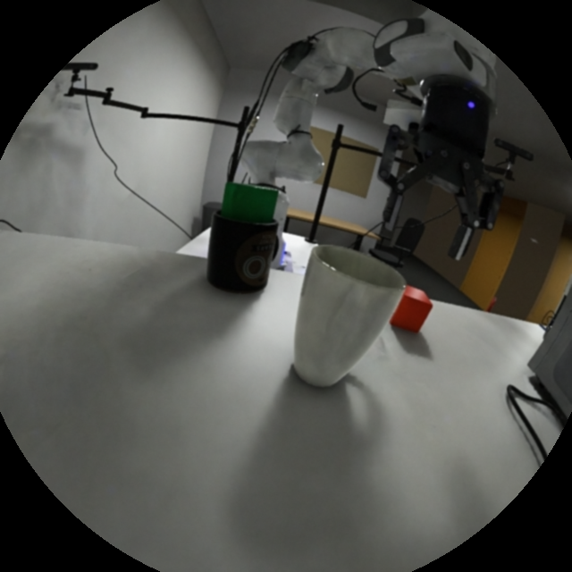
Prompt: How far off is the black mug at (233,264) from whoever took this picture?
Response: About 24.8 centimetres.

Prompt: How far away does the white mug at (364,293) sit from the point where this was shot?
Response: About 11.1 centimetres.

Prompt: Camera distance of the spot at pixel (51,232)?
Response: About 52.1 centimetres.

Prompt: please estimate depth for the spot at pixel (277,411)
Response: About 13.8 centimetres.

